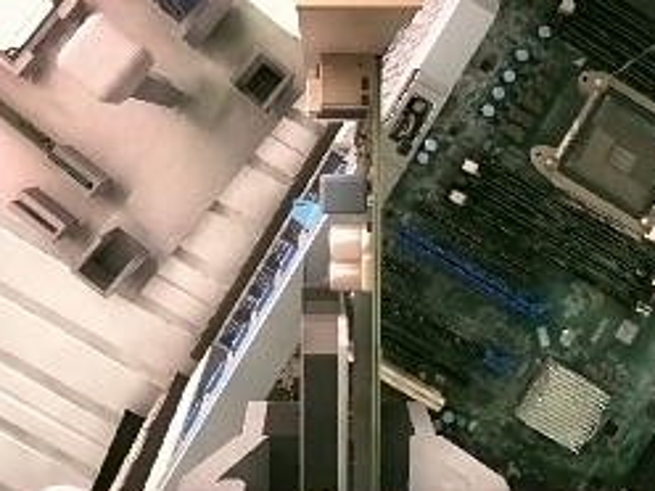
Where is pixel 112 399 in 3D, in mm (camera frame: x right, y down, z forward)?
(-147, 101, 405)

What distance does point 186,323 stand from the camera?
40.7cm

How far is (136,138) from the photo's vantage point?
0.369 metres

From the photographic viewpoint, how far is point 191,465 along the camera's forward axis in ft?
0.768

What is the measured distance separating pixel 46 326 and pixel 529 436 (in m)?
0.330

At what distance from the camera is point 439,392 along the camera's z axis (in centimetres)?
39.7

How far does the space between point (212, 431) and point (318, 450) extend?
102mm

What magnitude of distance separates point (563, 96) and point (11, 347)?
15.72 inches

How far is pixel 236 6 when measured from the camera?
357 millimetres

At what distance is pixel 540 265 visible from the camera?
38.6cm

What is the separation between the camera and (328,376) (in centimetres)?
13.8

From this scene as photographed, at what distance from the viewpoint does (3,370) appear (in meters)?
0.397

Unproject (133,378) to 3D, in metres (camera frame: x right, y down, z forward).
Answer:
(-0.132, 0.087, 0.404)

